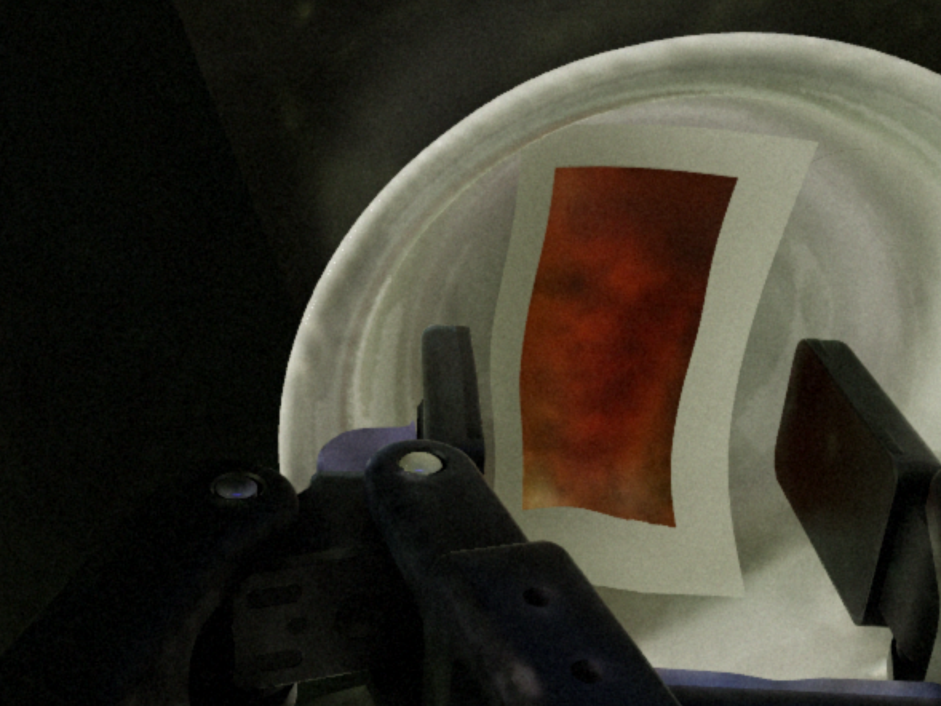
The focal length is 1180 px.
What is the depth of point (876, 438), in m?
0.137
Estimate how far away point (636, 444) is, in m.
0.208
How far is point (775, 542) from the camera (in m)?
0.211
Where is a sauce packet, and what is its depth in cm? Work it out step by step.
Pixel: (649, 323)
Endpoints: (492, 329), (739, 368)
Span in pixels = sqrt((739 - 492)^2 + (368 - 329)^2) = 250 px
Real span: about 4.3 cm
Depth = focal length * real span / span in pixels = 1180 * 4.3 / 250 = 20.3 cm
